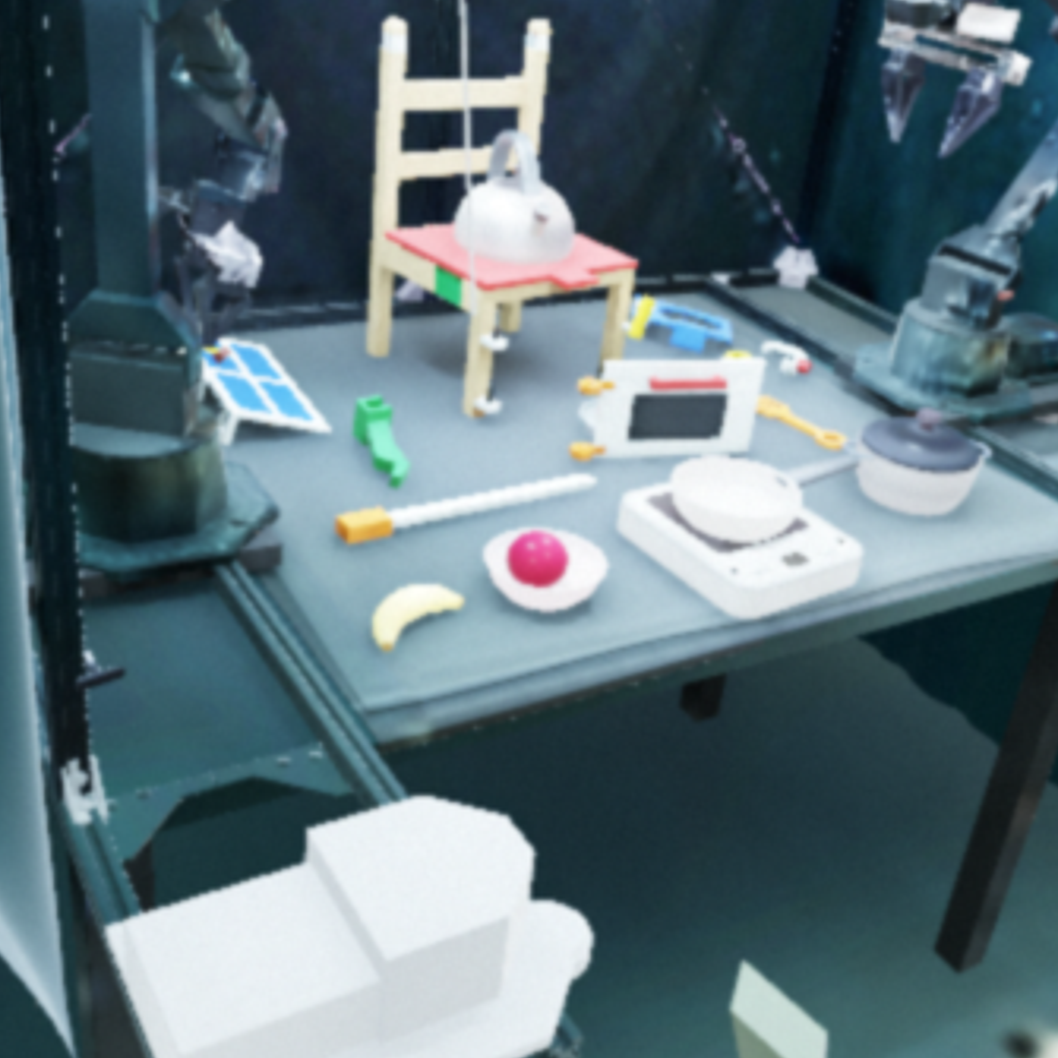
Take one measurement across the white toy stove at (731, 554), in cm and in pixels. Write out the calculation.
Physical size ≈ 20.5 cm
Opposite edges: (628, 537), (858, 577)
Apparent size = sqrt((858 - 628)^2 + (577 - 537)^2) = 233 px
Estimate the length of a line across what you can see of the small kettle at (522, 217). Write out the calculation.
Physical size ≈ 13.4 cm
Opposite edges: (522, 132), (522, 264)
Apparent size = 264 - 132 = 132 px
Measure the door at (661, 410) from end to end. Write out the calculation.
Physical size ≈ 19.2 cm
Opposite edges: (577, 410), (754, 410)
Apparent size = 754 - 577 = 177 px
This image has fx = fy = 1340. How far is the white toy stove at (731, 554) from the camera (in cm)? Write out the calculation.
Depth = focal length * physical size / apparent size = 1340 * 20.5 / 233 = 117.9 cm
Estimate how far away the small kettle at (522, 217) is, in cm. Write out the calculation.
Depth = focal length * physical size / apparent size = 1340 * 13.4 / 132 = 136.0 cm
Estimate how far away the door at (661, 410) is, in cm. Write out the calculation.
Depth = focal length * physical size / apparent size = 1340 * 19.2 / 177 = 145.4 cm
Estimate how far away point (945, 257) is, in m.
1.550
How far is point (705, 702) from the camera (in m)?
2.252
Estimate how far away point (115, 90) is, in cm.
94.5
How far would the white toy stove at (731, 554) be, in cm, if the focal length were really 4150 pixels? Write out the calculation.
Depth = focal length * physical size / apparent size = 4150 * 20.5 / 233 = 365.1 cm
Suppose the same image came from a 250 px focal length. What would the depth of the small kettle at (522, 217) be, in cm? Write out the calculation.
Depth = focal length * physical size / apparent size = 250 * 13.4 / 132 = 25.4 cm
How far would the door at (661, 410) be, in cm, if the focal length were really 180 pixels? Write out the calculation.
Depth = focal length * physical size / apparent size = 180 * 19.2 / 177 = 19.5 cm
